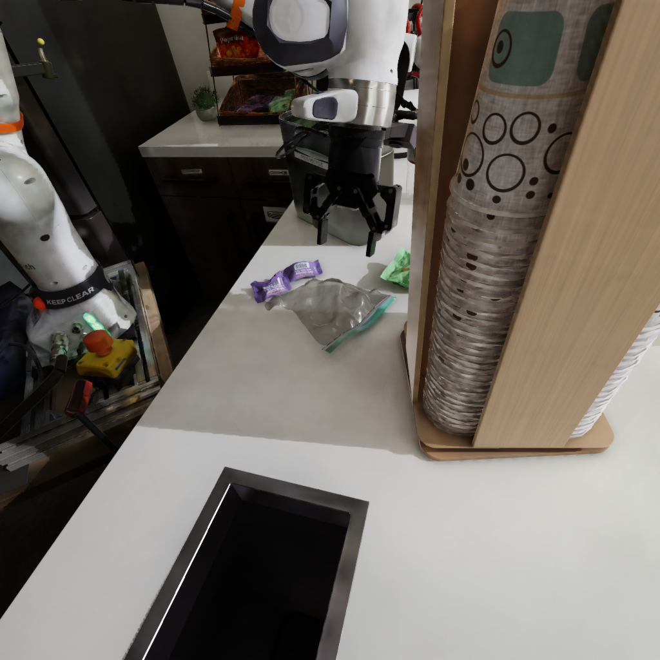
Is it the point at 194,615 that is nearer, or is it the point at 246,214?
the point at 194,615

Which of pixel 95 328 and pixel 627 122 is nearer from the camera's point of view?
pixel 627 122

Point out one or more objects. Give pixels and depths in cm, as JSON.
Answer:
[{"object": "cabinet door", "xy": [200, 235], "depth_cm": 164.7}, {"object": "clear plastic bag", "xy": [327, 312], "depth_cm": 62.6}]

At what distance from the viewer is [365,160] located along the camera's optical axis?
0.504 metres

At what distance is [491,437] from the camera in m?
0.424

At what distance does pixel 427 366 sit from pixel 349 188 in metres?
0.276

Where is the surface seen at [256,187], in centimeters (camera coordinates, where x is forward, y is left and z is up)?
(140.8, 27.1, 52.2)

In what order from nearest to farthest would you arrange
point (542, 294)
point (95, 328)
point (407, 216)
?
point (542, 294), point (95, 328), point (407, 216)

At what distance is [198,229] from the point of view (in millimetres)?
1625

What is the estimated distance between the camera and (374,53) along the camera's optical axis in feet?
1.445

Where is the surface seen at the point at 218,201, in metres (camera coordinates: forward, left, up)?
(1.496, 0.434, 0.502)

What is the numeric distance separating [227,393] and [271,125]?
1224 millimetres

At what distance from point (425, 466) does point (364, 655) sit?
0.627ft

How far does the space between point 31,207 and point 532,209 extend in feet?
2.162

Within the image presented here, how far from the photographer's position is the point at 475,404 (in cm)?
40.6

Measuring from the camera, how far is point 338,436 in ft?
1.628

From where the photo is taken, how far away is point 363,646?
34.6 centimetres

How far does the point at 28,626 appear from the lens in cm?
38.4
